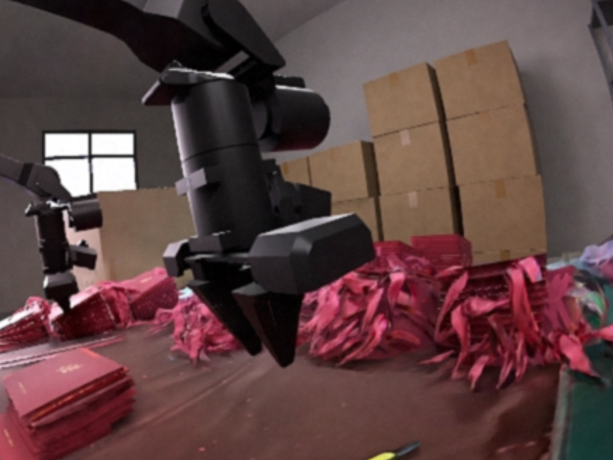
Operator: Compared with the spot at (x=412, y=135), is the spot at (x=482, y=159) farther from the camera? Answer in JSON.
Robot: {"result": false}
Operator: I'm trying to figure out how much farther back the spot at (x=485, y=255) is than the spot at (x=248, y=245). Any idea in metres? Round it. Answer in JSON.
Robot: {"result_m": 1.5}
Operator: At what distance from the camera does the spot at (x=539, y=241) appear in metres? Round it. Answer in JSON.
Robot: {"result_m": 1.5}
Operator: Depth of the spot at (x=489, y=182) from the viewer in metres? Round it. Answer in JSON.
Robot: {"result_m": 1.6}
